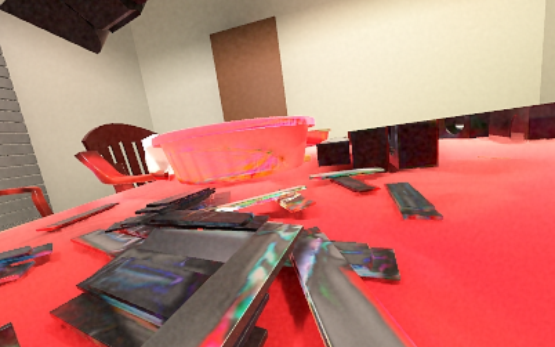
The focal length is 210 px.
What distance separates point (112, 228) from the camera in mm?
80

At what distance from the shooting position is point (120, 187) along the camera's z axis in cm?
60.1

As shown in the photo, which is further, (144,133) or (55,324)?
(144,133)

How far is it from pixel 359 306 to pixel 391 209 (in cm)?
5.4

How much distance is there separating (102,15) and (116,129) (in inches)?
22.70

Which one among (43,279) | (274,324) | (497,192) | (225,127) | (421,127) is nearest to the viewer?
(274,324)

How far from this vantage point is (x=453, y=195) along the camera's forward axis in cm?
8.1

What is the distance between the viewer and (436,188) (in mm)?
91

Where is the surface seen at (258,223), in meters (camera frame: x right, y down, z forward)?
(-0.006, 0.015, 0.060)

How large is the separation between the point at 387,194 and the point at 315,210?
0.035 m

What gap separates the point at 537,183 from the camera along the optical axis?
8.2 cm

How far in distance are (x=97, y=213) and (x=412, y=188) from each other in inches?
6.80

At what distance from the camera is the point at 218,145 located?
0.161 m

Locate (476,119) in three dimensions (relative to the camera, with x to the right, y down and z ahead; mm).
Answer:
(233, -62, 251)

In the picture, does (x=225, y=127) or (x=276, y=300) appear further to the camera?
(x=225, y=127)

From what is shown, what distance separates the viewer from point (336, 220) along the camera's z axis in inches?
2.82

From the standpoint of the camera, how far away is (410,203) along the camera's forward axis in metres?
0.071
